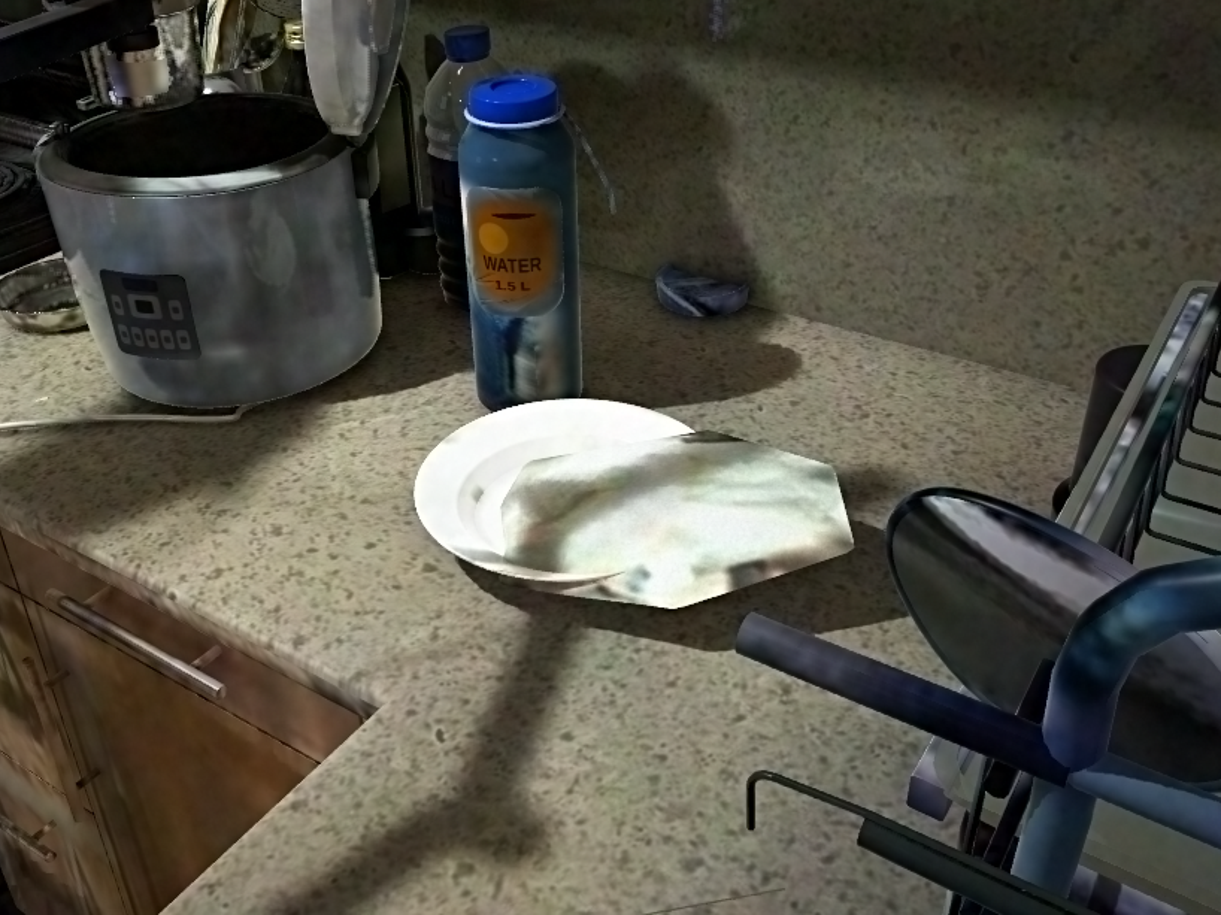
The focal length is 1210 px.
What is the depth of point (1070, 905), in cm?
24.8
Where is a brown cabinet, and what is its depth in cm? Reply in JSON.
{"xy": [141, 744], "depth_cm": 109.7}
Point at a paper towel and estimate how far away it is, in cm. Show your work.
Pixel: (739, 497)
Edges: (504, 551), (840, 493)
Size in the image = sqrt((840 - 504)^2 + (551 - 493)^2) = 341 px
Actual size: about 23.4 cm
Distance = focal length * actual size / size in the image = 1210 * 23.4 / 341 = 83.0 cm
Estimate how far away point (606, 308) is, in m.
1.218
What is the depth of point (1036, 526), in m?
0.280
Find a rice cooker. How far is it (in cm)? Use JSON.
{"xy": [154, 264], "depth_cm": 97.5}
